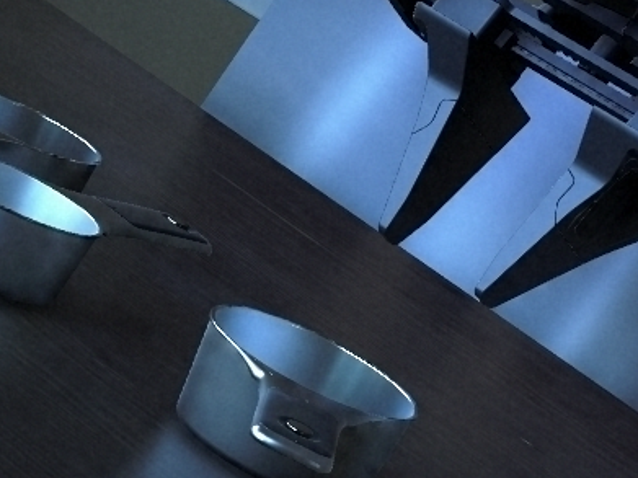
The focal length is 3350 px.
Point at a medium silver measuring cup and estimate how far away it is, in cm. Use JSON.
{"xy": [319, 423], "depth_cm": 98.6}
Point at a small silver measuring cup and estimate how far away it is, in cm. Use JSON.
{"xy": [26, 225], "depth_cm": 107.5}
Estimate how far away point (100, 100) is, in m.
1.469
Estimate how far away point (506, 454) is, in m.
1.225
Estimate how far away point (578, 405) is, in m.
1.363
